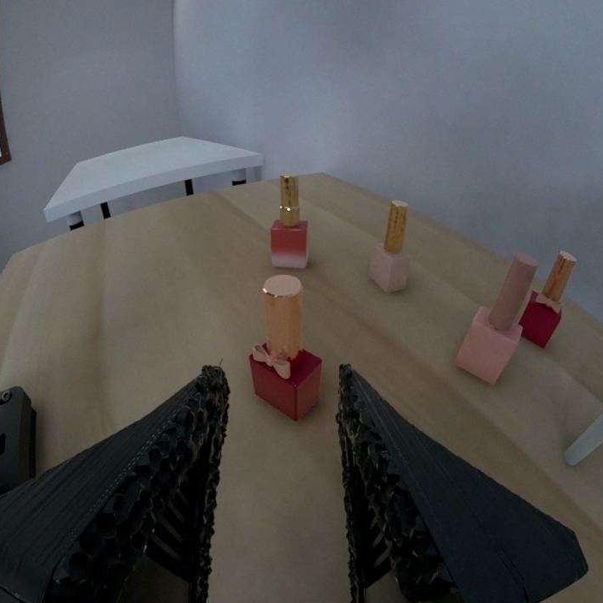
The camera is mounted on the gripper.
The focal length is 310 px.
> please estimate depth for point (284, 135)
0.672 m
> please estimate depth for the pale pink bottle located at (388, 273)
0.242 m
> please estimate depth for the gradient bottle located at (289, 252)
0.272 m
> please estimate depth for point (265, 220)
0.377 m
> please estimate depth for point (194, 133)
1.394 m
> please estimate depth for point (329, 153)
0.556 m
